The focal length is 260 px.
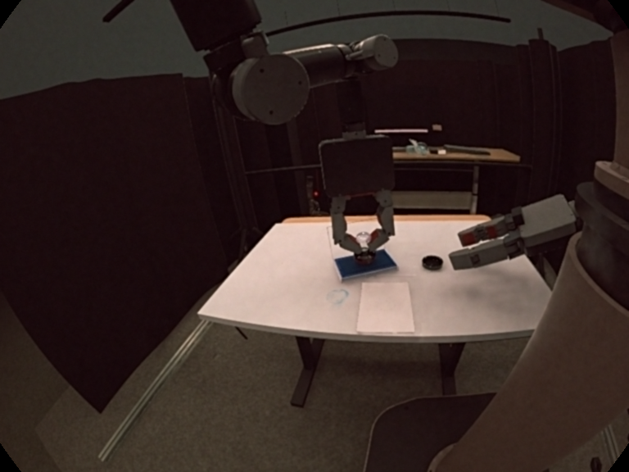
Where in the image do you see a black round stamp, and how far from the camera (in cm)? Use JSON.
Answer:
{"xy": [366, 236], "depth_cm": 56.8}

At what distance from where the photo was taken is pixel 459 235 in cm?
54.0

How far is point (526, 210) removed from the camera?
41.4cm

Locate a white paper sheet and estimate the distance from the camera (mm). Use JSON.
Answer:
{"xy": [389, 302], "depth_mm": 487}

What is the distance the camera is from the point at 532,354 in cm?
17.1

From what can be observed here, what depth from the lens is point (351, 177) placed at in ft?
1.646

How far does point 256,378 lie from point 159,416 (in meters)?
0.497

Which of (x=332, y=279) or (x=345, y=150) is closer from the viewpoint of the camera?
(x=345, y=150)

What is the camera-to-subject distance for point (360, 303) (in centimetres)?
49.9

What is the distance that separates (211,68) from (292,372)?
1.103m

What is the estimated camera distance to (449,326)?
0.400 m

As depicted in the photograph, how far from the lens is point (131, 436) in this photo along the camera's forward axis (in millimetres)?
673

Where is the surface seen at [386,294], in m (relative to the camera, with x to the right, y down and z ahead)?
(0.148, 0.121, 0.511)

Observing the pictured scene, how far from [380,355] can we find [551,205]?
0.909 m

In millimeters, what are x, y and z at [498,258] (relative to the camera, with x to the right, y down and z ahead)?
(342, 42, 398)

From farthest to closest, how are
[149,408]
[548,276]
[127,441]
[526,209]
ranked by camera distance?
[548,276], [149,408], [127,441], [526,209]

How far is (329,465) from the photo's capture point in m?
0.618

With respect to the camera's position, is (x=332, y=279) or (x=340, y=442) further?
(x=340, y=442)

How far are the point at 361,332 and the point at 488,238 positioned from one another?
355 millimetres
